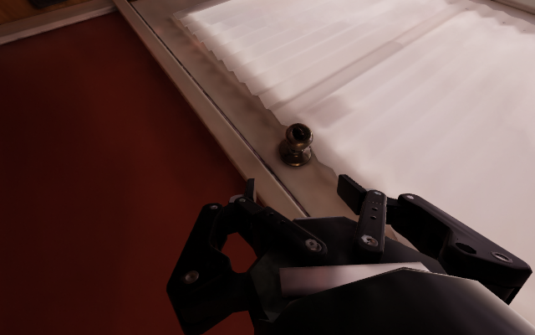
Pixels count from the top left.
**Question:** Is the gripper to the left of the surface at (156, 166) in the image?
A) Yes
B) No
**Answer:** B)

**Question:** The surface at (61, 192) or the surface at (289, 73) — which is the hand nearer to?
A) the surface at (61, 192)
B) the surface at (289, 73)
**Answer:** B)

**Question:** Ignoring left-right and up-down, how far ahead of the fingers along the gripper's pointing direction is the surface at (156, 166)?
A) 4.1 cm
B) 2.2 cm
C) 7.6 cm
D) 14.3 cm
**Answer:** D)

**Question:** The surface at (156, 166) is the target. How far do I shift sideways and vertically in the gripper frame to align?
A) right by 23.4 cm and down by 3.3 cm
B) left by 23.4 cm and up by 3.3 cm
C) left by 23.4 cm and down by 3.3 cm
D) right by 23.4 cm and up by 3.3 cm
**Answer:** C)

